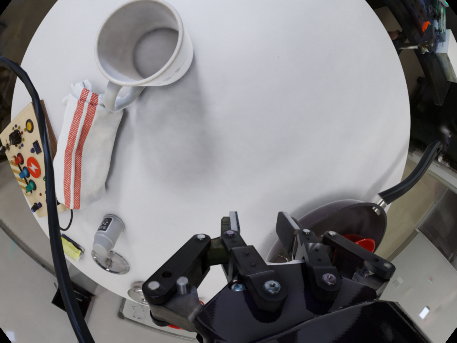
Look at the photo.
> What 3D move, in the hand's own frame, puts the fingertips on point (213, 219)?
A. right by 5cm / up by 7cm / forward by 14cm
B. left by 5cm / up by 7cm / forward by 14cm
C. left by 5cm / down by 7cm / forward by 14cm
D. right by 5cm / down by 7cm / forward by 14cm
C
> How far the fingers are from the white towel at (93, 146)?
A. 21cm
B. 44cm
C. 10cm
A
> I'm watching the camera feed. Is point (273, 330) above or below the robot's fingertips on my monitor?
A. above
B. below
B
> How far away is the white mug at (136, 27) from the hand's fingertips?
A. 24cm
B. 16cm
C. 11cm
A
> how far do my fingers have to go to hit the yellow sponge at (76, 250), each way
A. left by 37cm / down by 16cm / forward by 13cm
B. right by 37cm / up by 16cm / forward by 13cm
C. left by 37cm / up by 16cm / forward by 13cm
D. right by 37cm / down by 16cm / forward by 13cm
A
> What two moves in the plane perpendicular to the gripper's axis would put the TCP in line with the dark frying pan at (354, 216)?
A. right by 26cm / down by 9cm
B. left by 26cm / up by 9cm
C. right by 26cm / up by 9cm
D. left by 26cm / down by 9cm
A
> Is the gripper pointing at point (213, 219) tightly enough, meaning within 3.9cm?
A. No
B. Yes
A
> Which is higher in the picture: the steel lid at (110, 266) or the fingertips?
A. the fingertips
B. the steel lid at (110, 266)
A
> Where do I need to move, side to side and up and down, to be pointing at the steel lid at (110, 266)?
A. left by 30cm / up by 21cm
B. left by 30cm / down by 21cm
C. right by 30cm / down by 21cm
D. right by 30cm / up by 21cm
B
